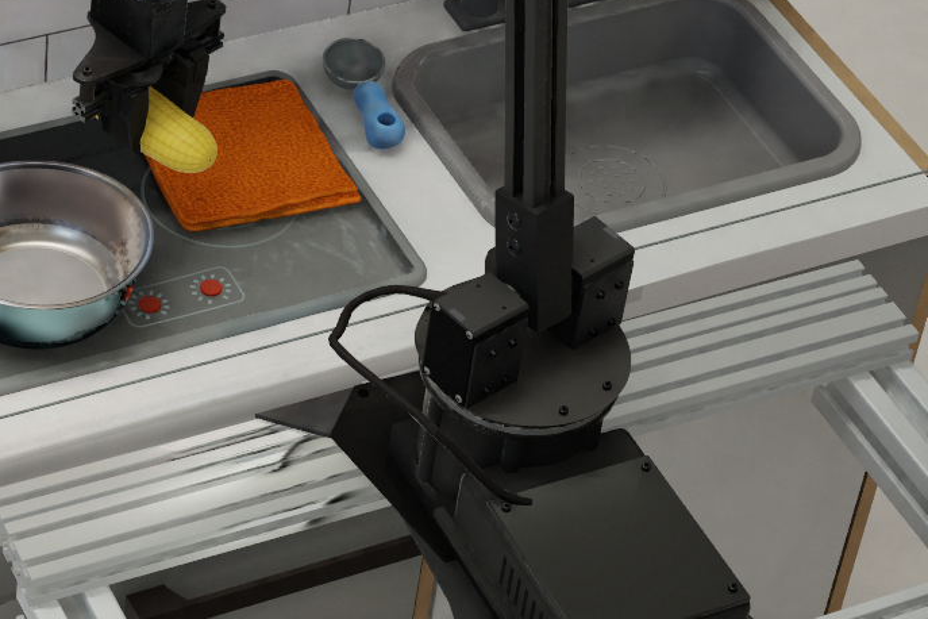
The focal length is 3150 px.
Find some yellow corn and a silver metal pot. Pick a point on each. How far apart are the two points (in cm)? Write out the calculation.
Yellow corn: at (189, 145), depth ≈ 164.2 cm
Silver metal pot: at (33, 261), depth ≈ 170.5 cm
Difference across the image ≈ 10.7 cm
Depth difference = 170.5 - 164.2 = 6.3 cm
Distance = sqrt(difference across the image^2 + depth difference^2) = sqrt(10.7^2 + 6.3^2) = 12.4 cm
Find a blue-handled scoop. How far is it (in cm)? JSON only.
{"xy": [354, 57], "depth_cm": 185.5}
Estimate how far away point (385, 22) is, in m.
1.897
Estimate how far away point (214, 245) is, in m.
1.727
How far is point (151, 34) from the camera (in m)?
1.618
